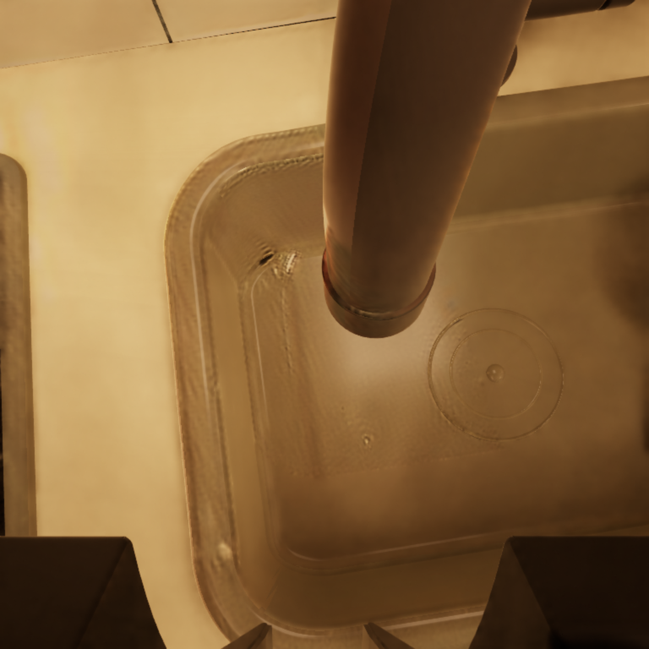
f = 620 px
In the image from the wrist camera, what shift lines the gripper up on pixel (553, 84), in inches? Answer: 3.5 right, 4.7 up
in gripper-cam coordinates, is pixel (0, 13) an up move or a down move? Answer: up
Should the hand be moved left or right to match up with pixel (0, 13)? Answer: left
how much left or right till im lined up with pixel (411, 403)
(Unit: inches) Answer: 1.6 right
